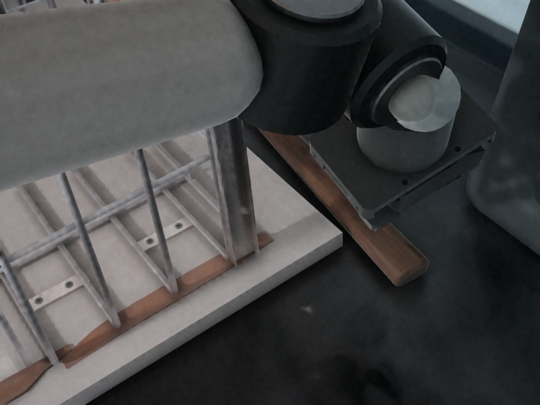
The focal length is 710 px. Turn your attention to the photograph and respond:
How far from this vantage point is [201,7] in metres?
0.267

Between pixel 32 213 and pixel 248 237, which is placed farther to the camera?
pixel 32 213

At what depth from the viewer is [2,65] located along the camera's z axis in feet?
0.748

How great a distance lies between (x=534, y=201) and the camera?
0.557 m

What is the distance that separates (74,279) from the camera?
1.837 feet

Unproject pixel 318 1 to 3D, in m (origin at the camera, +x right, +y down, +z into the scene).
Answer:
(0.019, -0.078, 0.275)

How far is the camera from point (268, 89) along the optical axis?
0.950 feet

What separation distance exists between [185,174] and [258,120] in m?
0.331

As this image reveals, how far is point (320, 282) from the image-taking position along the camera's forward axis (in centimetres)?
56.7

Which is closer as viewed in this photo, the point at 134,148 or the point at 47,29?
the point at 47,29

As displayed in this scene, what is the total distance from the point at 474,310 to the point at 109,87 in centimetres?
38.0

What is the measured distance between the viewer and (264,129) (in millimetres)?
307

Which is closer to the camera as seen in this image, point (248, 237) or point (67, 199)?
point (67, 199)

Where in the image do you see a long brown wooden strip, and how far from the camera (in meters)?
(135, 315), 0.533 meters

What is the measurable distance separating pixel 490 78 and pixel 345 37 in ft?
1.672

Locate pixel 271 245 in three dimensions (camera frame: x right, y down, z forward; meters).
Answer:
(0.001, 0.035, 0.574)

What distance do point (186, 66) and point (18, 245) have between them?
1.281 feet

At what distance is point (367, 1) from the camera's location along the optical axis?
28.8 cm
